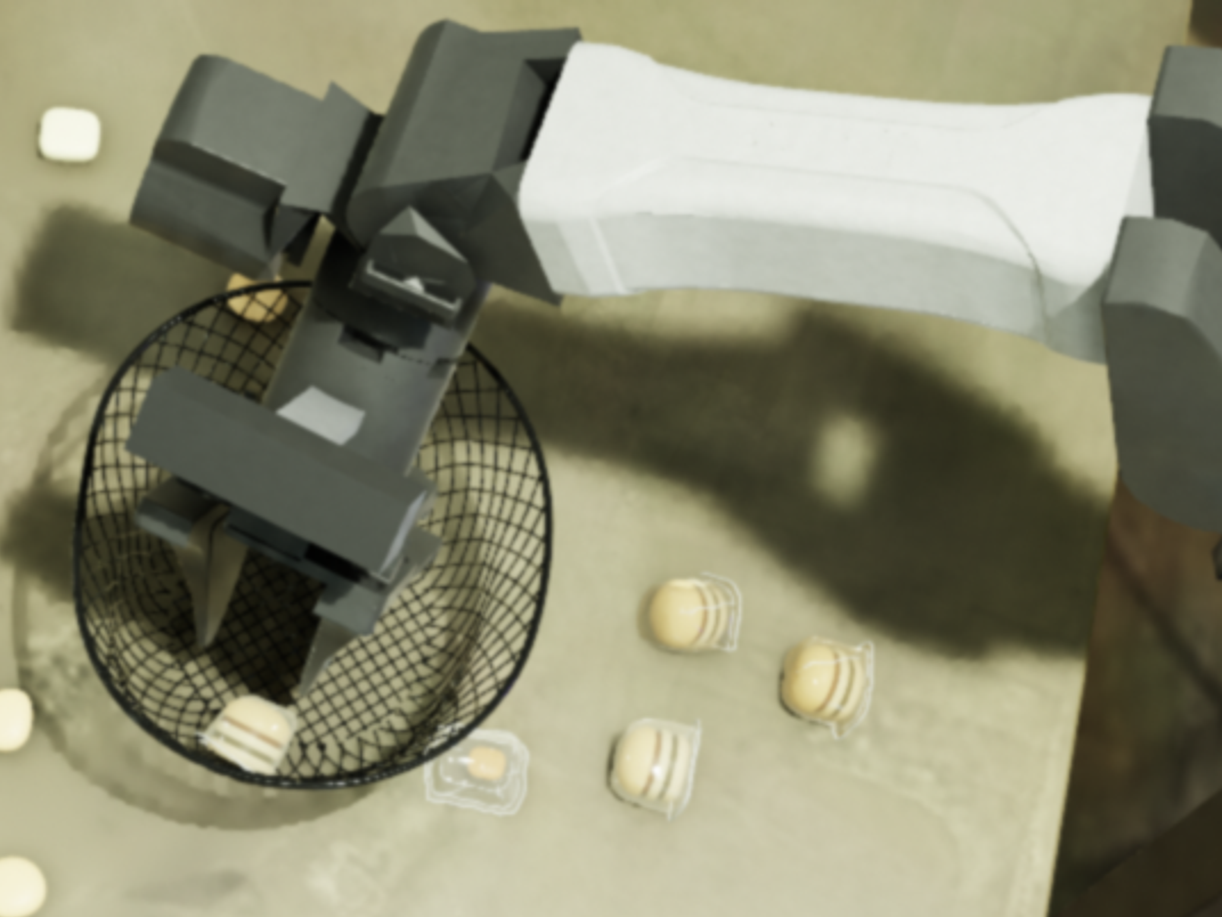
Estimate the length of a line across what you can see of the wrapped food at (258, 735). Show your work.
Actual size ≈ 2.9 cm
Endpoints: (219, 715), (286, 749)
Apparent size = √((286 - 219)² + (749 - 715)²) = 75 px
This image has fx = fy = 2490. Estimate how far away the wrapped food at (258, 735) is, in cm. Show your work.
Depth = focal length · actual size / apparent size = 2490 · 2.9 / 75 = 96.3 cm
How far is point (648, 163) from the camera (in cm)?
73.5
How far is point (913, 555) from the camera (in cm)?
106.1
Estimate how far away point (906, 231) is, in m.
0.71
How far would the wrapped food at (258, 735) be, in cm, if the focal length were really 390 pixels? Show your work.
Depth = focal length · actual size / apparent size = 390 · 2.9 / 75 = 15.1 cm
